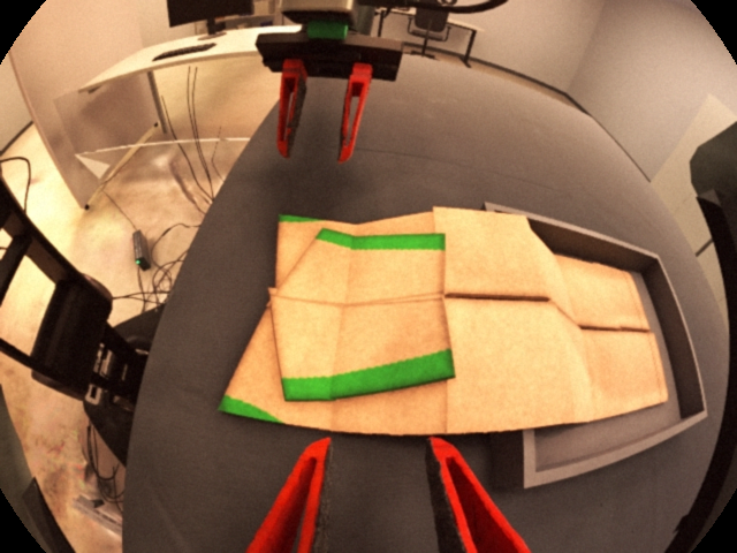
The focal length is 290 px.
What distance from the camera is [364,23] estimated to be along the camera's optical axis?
16.1 centimetres

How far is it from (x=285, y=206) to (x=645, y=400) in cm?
38.7

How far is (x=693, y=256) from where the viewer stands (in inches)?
13.96

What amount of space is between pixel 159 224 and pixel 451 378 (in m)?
1.767

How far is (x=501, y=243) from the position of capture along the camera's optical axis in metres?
0.193

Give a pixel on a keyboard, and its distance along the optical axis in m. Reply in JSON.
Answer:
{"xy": [196, 48], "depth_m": 0.972}

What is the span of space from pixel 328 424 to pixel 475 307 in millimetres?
110

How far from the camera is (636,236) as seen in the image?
32.4 cm

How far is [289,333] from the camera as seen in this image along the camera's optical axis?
0.573ft

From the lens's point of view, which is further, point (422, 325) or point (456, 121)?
point (456, 121)

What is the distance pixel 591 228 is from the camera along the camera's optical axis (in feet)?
1.003

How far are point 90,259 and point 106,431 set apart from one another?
1.211 metres

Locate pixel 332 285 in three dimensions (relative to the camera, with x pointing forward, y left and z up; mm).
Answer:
(198, 25, -6)

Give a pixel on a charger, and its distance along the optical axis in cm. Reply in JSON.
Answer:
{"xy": [142, 257], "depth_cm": 112.0}

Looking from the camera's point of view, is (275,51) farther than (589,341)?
No

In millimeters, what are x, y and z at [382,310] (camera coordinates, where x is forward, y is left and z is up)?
(179, -9, -21)

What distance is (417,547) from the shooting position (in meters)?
0.119

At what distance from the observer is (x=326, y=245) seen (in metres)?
0.215

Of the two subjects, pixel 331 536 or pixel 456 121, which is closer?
pixel 331 536
